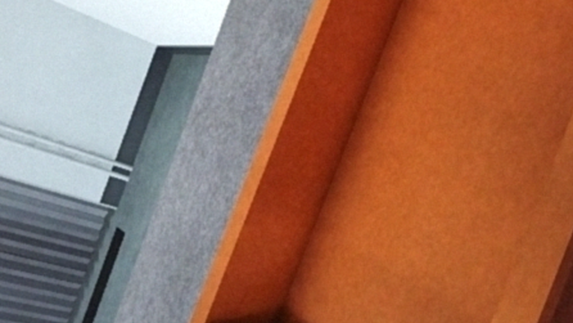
> Depth check: is the spot at (x=452, y=197) in front of the spot at (x=212, y=102) from the camera's point of view? (yes/no)
Yes
> What's the camera's distance to the orange container at (x=411, y=194)? Roughly is fine. Spell it out.
Forty-six centimetres
> Which of the spot at (x=333, y=30) and the spot at (x=174, y=216) is the camera farther from?
The spot at (x=174, y=216)
> How far away does the spot at (x=314, y=157) sit from the point where this was shot? Roughly is fine. Spell it out.
Fifty-three centimetres
> Find the distance between the spot at (x=274, y=55) and the camera. Roughly is fine. Spell it out.
Sixty-nine centimetres
> Estimate depth: the spot at (x=168, y=215). Roughly is fine. Spell it out.
Seventy-eight centimetres
> how far is it the spot at (x=333, y=30) to the orange container at (x=411, y=194)
Roughly is fine. Spell it out.
Fourteen centimetres
